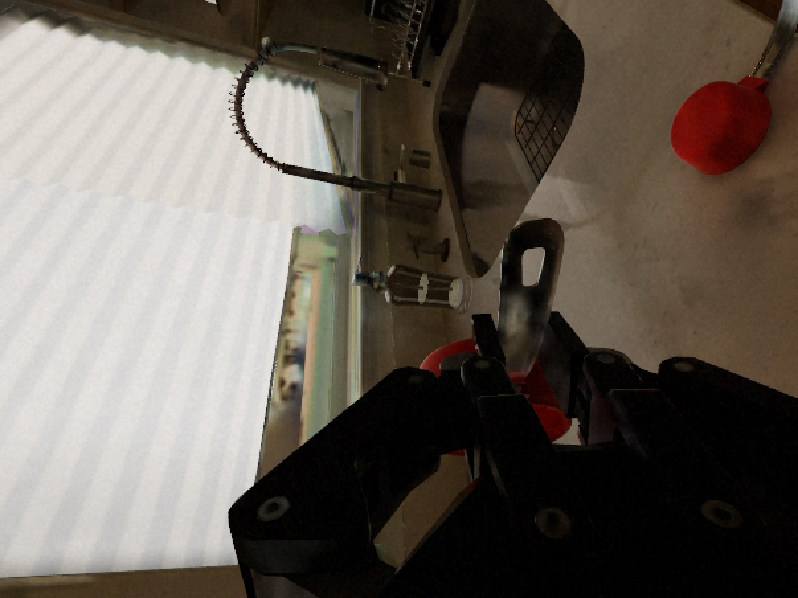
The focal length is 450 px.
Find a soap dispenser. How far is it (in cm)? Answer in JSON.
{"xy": [421, 283], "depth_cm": 77.8}
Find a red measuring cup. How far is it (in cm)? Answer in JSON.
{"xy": [699, 126], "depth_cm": 32.1}
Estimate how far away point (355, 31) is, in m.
1.82
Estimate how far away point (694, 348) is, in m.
0.34
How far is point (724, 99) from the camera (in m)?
0.30
